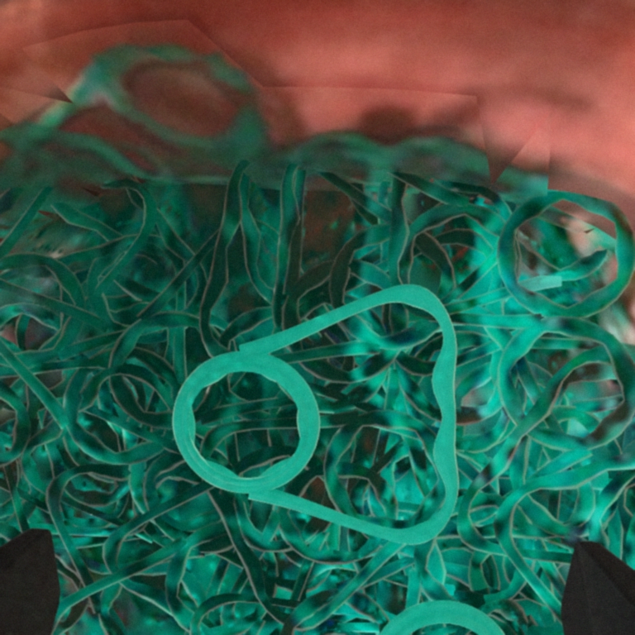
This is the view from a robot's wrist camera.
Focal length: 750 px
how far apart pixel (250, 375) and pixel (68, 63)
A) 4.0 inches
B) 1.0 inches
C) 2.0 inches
A)
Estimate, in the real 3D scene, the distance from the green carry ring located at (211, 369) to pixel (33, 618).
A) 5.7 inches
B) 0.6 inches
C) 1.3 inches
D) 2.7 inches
D)
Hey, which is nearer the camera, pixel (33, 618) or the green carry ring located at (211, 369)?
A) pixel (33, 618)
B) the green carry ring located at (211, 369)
A)
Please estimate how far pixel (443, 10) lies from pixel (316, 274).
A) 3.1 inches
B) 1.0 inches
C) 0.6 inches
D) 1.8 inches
A)
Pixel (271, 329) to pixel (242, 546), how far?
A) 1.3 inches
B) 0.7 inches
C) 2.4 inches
C)
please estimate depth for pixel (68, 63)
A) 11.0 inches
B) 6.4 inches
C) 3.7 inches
B)
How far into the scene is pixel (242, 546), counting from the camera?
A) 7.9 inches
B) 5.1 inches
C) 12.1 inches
A)
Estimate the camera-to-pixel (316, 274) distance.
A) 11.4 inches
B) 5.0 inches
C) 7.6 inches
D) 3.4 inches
C)
